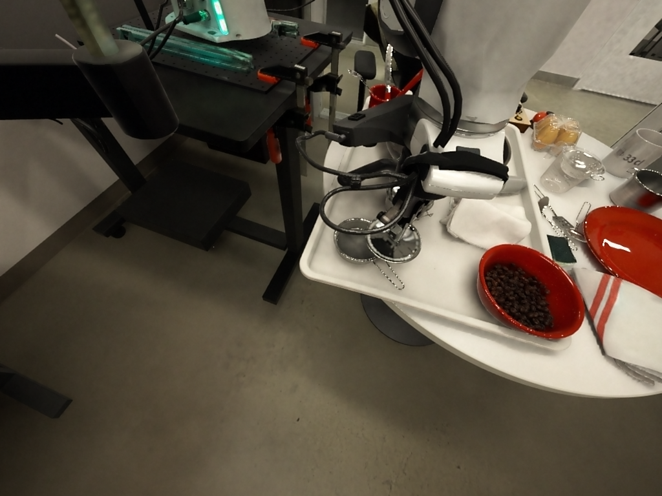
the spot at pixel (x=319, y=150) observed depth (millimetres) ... 1806
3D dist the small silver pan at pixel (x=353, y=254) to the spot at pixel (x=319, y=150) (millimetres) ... 1531
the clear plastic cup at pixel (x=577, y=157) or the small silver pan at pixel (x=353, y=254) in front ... small silver pan
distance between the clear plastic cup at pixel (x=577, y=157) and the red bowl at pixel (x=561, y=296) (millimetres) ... 400
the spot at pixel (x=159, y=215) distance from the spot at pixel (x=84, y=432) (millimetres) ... 838
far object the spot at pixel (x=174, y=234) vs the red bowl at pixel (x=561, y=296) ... spot at pixel (x=174, y=234)
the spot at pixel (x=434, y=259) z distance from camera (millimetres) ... 475
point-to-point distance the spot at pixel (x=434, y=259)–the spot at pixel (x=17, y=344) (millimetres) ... 1595
